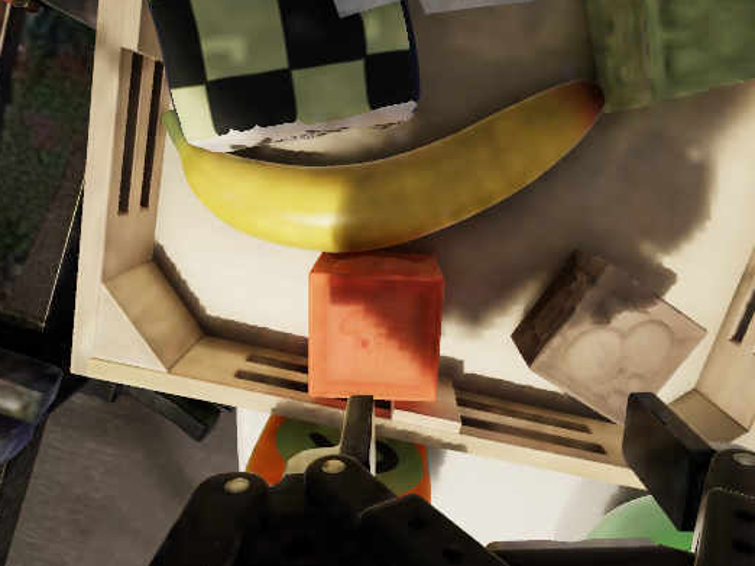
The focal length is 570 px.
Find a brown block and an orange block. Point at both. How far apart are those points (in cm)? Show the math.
Brown block: pixel (621, 338), depth ≈ 23.7 cm
Orange block: pixel (362, 314), depth ≈ 22.9 cm
Offset in the image plane ≈ 10.7 cm
Depth offset = 23.7 − 22.9 = 0.8 cm
Total distance = √(offset in the image plane² + depth offset²) = √(10.7² + 0.8²) = 10.7 cm
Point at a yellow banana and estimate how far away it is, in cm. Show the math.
Pixel: (443, 191)
Edge pixels: (189, 186), (561, 158)
Size in pixels = √((561 − 189)² + (186 − 158)²) = 373 px
Real size ≈ 15.3 cm
Distance = focal length × real size / size in pixels = 570 × 15.3 / 373 = 23.4 cm
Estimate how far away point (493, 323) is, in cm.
28.7
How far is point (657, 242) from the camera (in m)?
0.278
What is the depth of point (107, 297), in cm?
22.5
